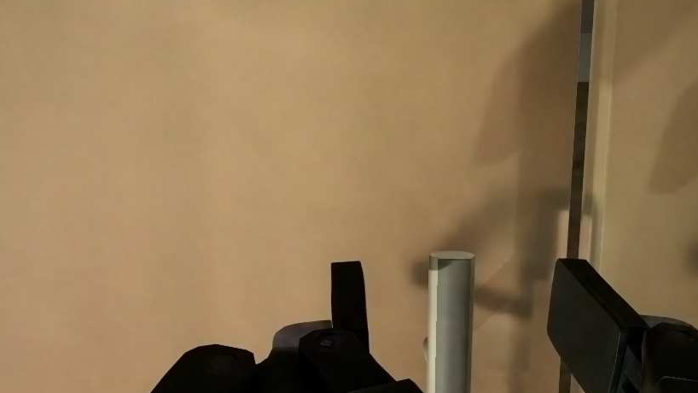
TCP to point (625, 248), side/vertical/depth components? (in m)

0.053m right; 0.001m up; 0.024m forward

